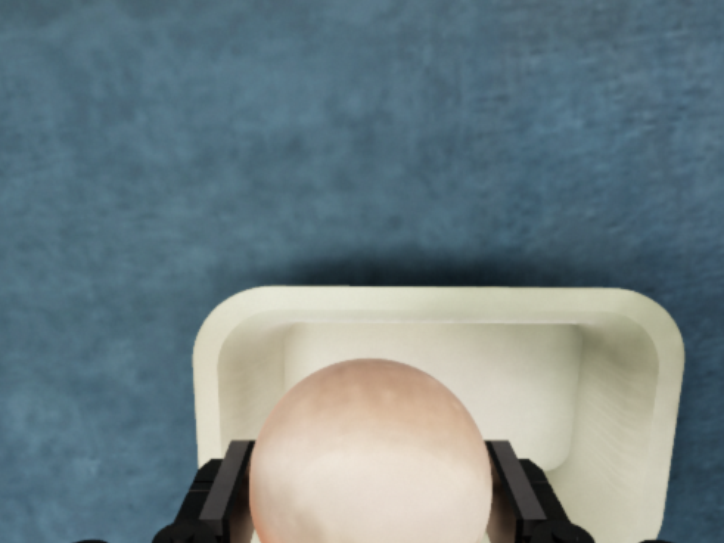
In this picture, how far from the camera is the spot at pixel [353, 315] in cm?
~22.9cm
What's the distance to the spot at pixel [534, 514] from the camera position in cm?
~13.0cm
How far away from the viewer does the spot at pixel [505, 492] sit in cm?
~13.9cm
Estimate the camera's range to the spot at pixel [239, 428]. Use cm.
~24.3cm
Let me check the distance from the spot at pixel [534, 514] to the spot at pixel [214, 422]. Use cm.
~14.2cm
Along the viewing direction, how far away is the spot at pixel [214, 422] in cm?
~23.6cm
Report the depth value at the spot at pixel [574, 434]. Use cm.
~28.3cm
